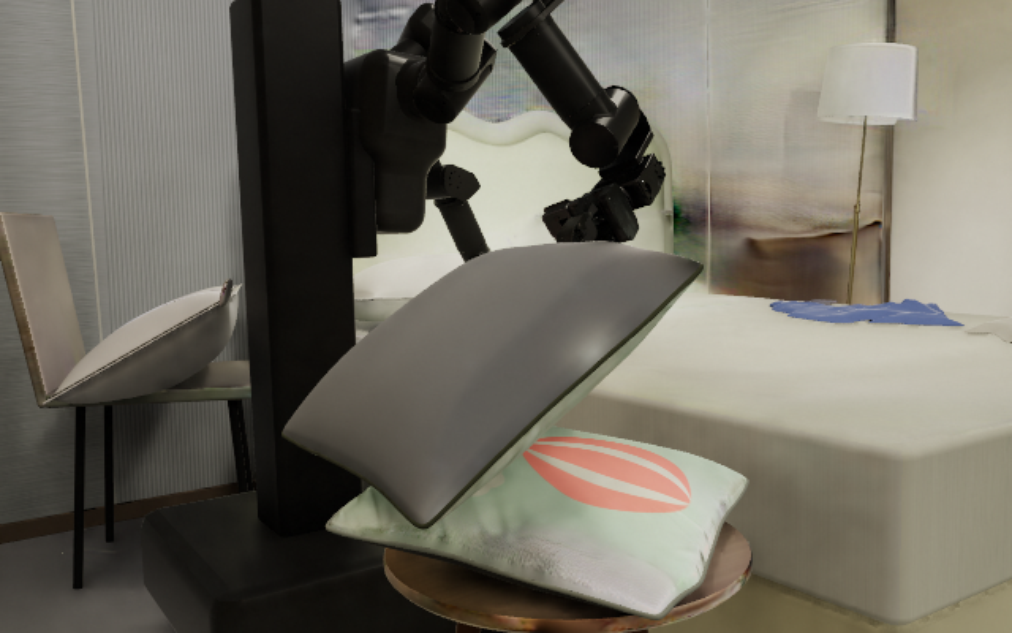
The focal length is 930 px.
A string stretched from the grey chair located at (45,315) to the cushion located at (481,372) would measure 5 feet.
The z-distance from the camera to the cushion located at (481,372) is 3 feet.
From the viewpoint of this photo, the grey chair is 7 feet away.
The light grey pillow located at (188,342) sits 7 feet from the camera.
